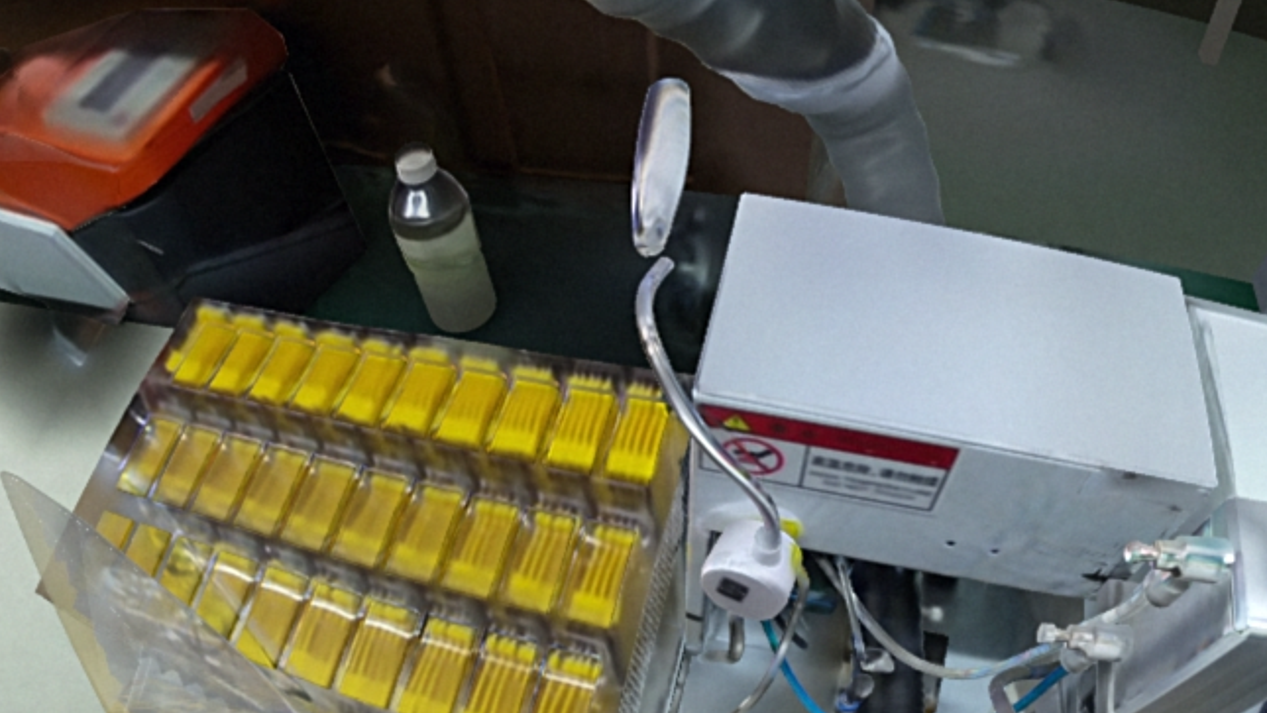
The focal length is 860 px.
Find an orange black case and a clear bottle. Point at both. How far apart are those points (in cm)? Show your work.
Orange black case: pixel (207, 114), depth ≈ 63.0 cm
Clear bottle: pixel (440, 252), depth ≈ 67.5 cm
Difference in the image plane ≈ 21.9 cm
Depth difference = 67.5 − 63.0 = 4.5 cm
Total distance = √(difference in the image plane² + depth difference²) = √(21.9² + 4.5²) = 22.4 cm
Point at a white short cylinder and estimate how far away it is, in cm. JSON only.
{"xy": [749, 578], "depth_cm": 32.7}
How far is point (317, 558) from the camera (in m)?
0.500
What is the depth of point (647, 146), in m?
0.370
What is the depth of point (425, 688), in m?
0.443
